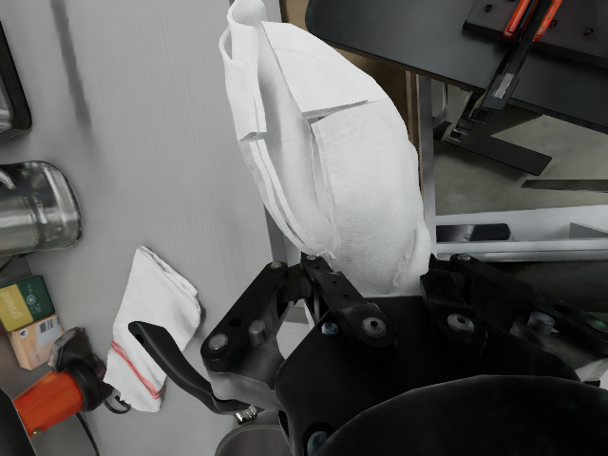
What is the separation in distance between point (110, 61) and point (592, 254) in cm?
90.8

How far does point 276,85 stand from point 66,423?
3.030 feet

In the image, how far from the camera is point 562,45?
192 mm

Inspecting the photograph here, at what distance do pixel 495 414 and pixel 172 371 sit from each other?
1.147ft

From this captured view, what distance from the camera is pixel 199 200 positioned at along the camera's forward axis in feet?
1.06

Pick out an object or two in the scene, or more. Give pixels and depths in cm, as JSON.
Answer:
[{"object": "orange moka pot", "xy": [35, 404], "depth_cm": 43.0}, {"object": "white towel", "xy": [322, 137], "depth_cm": 8.6}]

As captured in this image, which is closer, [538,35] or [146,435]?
[538,35]

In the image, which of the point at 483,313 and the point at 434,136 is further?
the point at 434,136

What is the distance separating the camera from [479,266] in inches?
4.36

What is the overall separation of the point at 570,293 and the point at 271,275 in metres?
0.50

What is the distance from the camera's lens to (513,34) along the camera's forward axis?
20.1 centimetres

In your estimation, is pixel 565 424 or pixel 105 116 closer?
pixel 565 424

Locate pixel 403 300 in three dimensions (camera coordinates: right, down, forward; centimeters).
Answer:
(3.9, 2.9, 9.3)

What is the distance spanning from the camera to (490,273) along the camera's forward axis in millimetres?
105

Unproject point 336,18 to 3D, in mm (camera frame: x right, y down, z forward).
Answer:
(35, -227, 255)

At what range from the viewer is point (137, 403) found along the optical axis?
473mm

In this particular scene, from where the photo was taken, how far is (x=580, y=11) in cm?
18.5

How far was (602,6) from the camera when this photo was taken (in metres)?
0.18
